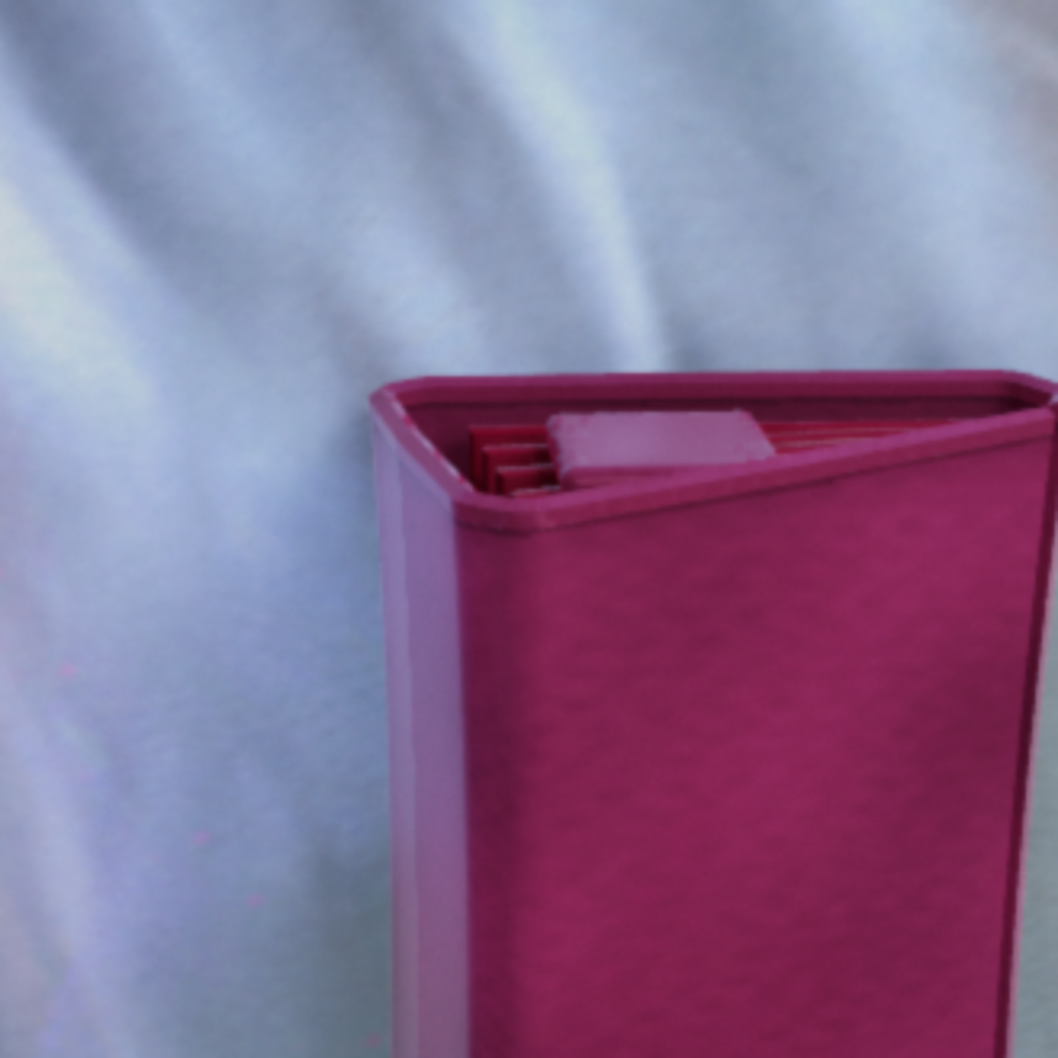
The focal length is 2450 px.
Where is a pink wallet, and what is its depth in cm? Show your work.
Position in the image: (754, 786)
Opposite edges: (389, 894), (1025, 878)
Size in pixels = √((1025 − 389)² + (894 − 878)²) = 636 px
Physical size ≈ 6.7 cm
Distance = focal length × physical size ÷ size in pixels = 2450 × 6.7 ÷ 636 = 25.8 cm
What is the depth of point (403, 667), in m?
0.246
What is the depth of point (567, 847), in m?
0.226
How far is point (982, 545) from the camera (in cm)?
24.1
